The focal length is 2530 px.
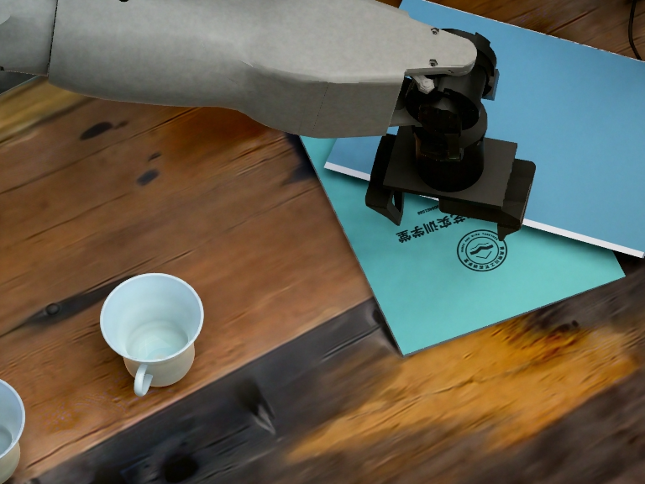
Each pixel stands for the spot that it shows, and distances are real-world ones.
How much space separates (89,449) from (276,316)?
20.4 centimetres

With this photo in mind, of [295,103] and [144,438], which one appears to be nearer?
[295,103]

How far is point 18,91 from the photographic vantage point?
2.369 m

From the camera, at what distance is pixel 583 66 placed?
234.1cm

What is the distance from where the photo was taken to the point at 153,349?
2.210 meters

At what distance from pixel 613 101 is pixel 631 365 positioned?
10.77 inches

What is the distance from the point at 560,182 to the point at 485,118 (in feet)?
0.692

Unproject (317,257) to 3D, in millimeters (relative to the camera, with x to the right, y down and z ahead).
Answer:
(-5, 14, 2260)

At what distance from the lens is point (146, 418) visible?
2.181 meters

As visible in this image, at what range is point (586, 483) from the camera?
2.113m

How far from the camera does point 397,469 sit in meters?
2.137

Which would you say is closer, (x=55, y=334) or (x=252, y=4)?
(x=252, y=4)

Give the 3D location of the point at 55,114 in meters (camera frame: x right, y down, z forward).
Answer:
(-0.247, -0.118, 2.353)

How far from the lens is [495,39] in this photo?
2.363 m

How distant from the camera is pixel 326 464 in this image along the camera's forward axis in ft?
7.041

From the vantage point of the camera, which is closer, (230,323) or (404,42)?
(404,42)

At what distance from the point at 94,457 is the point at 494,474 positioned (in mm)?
341
